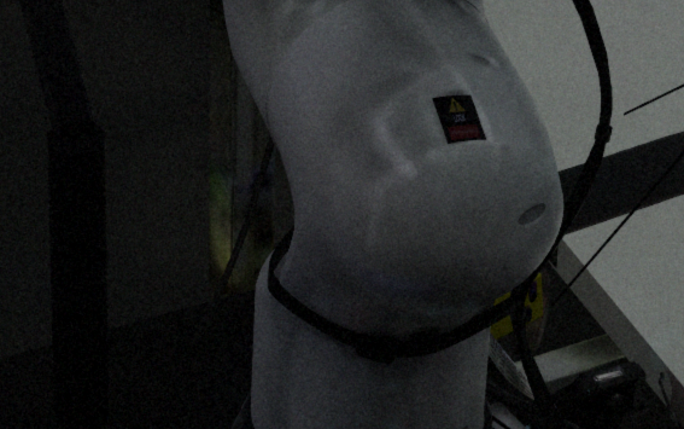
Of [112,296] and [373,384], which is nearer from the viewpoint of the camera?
[373,384]

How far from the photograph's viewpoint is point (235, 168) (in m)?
3.012

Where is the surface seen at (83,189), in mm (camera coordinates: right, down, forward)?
(-132, -13, 2349)

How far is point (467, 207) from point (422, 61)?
73 mm

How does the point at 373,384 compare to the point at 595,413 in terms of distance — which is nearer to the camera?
the point at 373,384

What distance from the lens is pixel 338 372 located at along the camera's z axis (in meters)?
2.094

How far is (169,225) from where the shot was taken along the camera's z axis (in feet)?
12.302

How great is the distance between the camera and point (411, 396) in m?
2.104

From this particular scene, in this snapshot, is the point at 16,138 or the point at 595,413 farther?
the point at 16,138

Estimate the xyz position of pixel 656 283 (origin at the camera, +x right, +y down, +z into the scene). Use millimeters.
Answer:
(171, 37, 2494)

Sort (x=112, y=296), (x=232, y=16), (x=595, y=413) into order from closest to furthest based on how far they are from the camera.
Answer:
(x=232, y=16) < (x=595, y=413) < (x=112, y=296)

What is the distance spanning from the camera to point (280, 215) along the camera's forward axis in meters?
3.763

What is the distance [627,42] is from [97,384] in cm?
42.0

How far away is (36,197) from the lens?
3.775 m

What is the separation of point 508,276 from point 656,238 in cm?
55.1

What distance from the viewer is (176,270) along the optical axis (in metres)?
3.705

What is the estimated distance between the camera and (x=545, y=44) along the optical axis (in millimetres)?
2664

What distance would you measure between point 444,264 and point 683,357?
504 mm

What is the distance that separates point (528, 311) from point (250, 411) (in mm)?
354

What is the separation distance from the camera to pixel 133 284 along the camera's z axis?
368.9cm

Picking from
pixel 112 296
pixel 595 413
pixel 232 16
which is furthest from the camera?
pixel 112 296

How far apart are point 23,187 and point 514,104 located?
1832 millimetres

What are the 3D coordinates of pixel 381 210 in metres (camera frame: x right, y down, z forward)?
(0.017, -0.002, 1.958)
